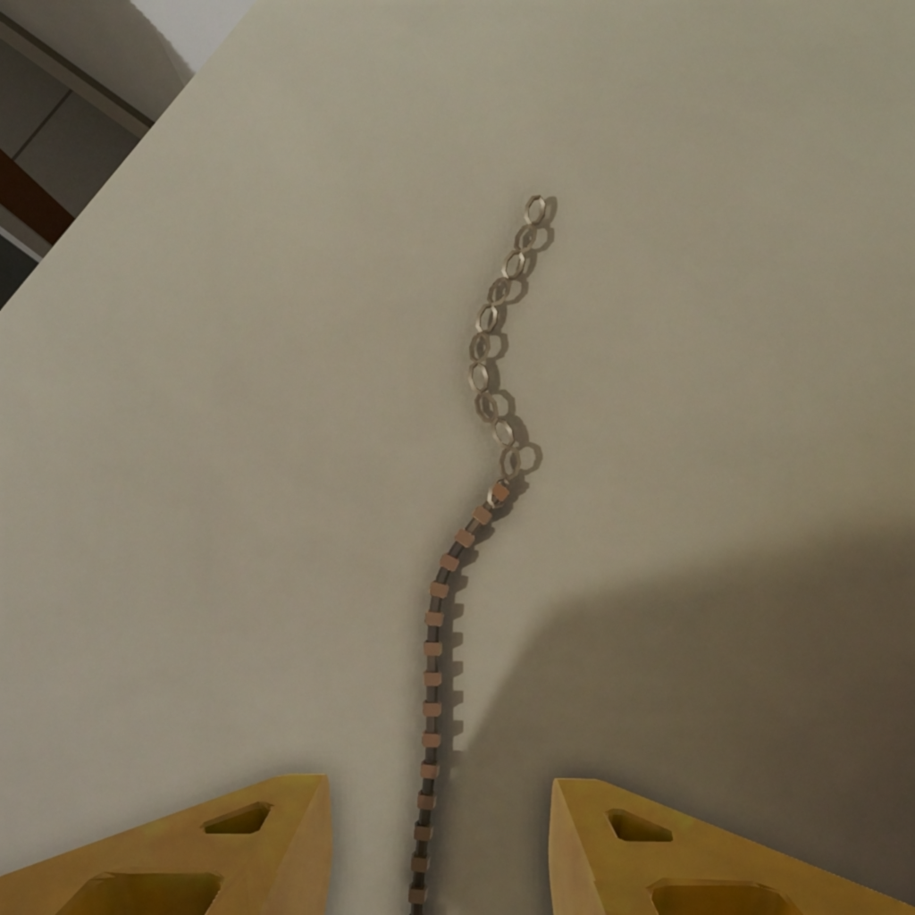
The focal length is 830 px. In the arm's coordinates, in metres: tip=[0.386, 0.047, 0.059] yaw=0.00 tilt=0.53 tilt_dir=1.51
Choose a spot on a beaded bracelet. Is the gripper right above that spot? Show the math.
Beaded bracelet: at (440, 589)
Spot straight below the gripper: (434, 770)
Offset right in the picture ~ 0.001 m
Offset up in the picture ~ 0.024 m
Picture right, in the arm's axes = (cos(yaw), sin(yaw)) = (cos(0.00), sin(0.00)) = (1.000, 0.000)
Picture up, in the arm's axes = (-sin(yaw), cos(yaw)) = (0.000, 1.000)
Move = offset right * picture right + offset up * picture up = 0.001 * (1.000, 0.000) + 0.024 * (0.000, 1.000) = (0.001, 0.024) m
Goal = tip + move = (0.386, 0.047) + (0.001, 0.024) = (0.387, 0.071) m
Distance to move = sqrt(0.001**2 + 0.024**2) = 0.024 m
Lined up (within 0.02 m)? 0.024 >= 0.02, so no
